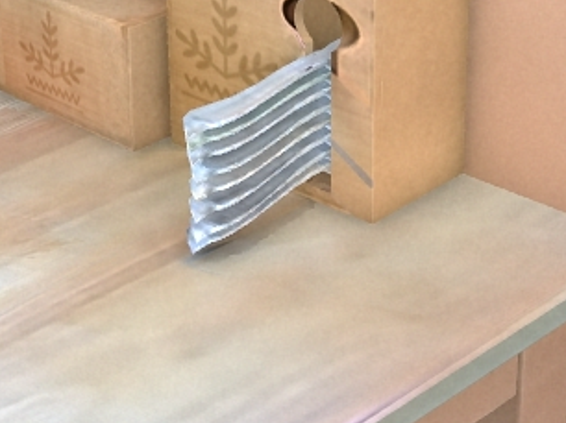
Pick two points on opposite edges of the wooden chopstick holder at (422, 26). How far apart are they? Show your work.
Real size ≈ 18.4 cm
Opposite edges: (168, 56), (465, 66)
Apparent size = √((465 - 168)² + (66 - 56)²) = 297 px
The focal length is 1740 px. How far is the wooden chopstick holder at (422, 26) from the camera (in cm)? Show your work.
Distance = focal length × real size / apparent size = 1740 × 18.4 / 297 = 107.8 cm
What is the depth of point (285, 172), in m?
1.004
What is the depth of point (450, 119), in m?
1.031
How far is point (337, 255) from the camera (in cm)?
97.2
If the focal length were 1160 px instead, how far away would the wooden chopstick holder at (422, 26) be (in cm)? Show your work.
Distance = focal length × real size / apparent size = 1160 × 18.4 / 297 = 71.9 cm
